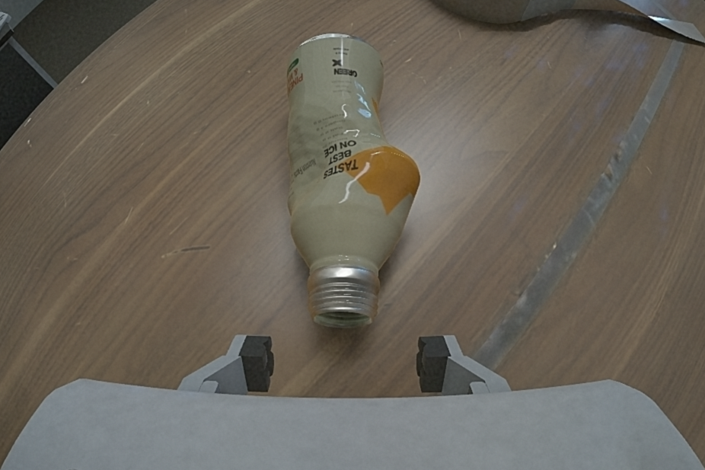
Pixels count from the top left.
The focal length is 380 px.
pointing at the bottle: required horizontal and vertical move
Answer: right: 13mm; up: 52mm
pixel (575, 59) or pixel (610, 329) closer to fingers
Answer: pixel (610, 329)
How far away from the fingertips is pixel (331, 139)?
Answer: around 113mm
What's the remaining forward stroke to the bottle?
Answer: around 56mm
